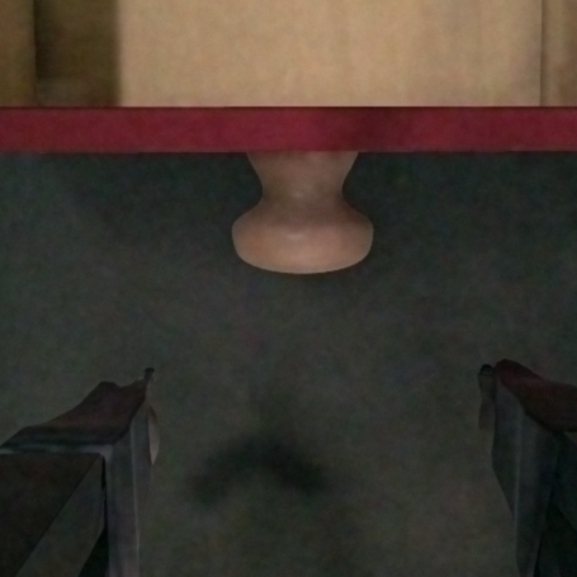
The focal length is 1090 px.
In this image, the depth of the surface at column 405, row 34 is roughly 22 cm.
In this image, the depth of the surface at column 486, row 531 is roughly 25 cm.
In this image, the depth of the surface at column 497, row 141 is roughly 14 cm.
